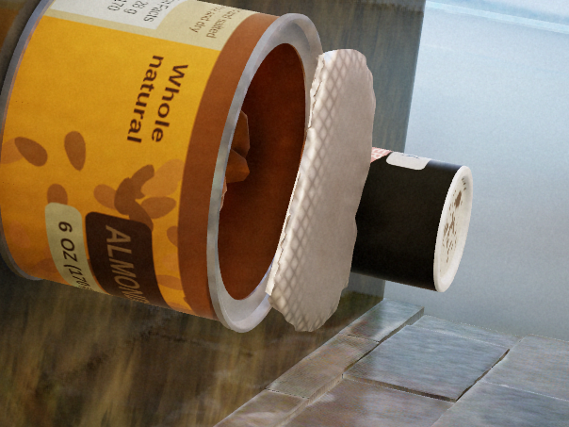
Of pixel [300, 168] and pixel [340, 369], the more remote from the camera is pixel [340, 369].
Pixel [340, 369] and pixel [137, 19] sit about 13.7 inches from each other.
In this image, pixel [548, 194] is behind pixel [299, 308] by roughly 28.9 inches.
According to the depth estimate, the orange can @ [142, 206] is 21.8 inches from the camera.
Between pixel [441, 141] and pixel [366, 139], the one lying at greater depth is pixel [441, 141].
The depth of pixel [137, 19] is 22.4 inches.
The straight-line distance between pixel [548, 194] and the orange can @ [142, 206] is 32.2 inches.
